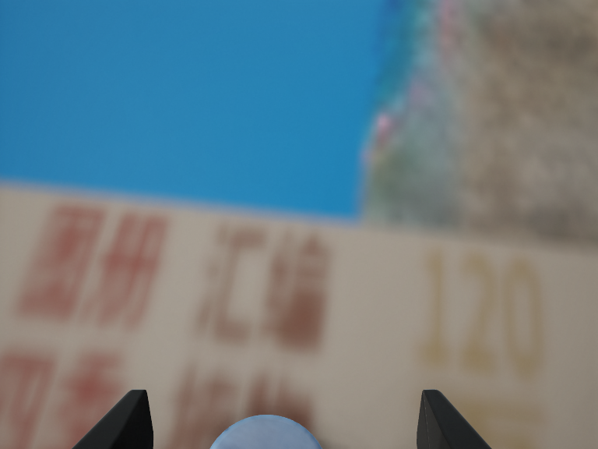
Query: Find the distance between point (408, 285) and the camera. Roughly is fine.
Result: 0.20 m
Query: Pick the nearer of point (26, 435) and point (15, 210).
Result: point (26, 435)
Query: Depth to point (423, 232), please. Roughly is fine.
Result: 0.21 m
Query: Say the depth of point (129, 358). Roughly is fine.
Result: 0.19 m
Query: Could you estimate how far point (60, 76) is from the camera? Roughly is fine.
Result: 0.24 m
